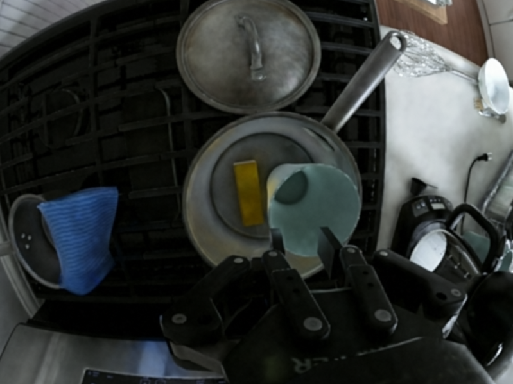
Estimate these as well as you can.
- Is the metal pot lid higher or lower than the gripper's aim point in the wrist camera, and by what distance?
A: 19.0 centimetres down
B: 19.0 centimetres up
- B
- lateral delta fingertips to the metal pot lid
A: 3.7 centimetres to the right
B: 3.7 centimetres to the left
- B
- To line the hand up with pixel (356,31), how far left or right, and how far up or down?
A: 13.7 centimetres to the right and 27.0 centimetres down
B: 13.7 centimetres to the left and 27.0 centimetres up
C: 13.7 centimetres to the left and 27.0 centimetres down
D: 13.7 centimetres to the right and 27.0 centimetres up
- D
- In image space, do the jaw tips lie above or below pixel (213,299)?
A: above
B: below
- A
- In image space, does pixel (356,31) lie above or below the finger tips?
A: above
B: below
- A
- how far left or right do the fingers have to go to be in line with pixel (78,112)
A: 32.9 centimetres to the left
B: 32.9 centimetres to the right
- A
